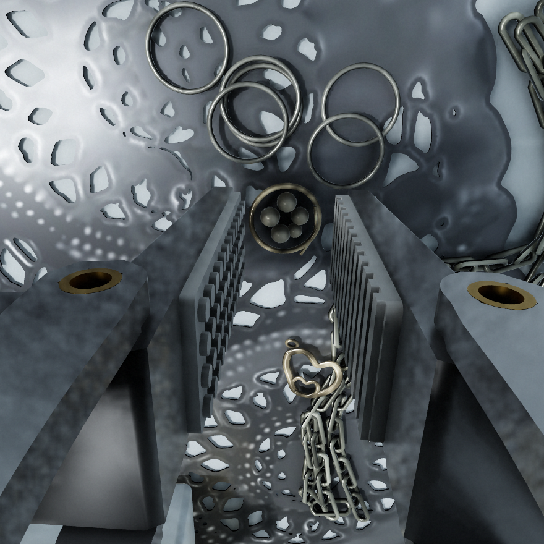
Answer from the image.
The width across the open heart jewelry at column 292, row 379 works out to 0.8 inches.
Seen from the camera, the open heart jewelry at column 292, row 379 lies at a depth of 5.6 inches.
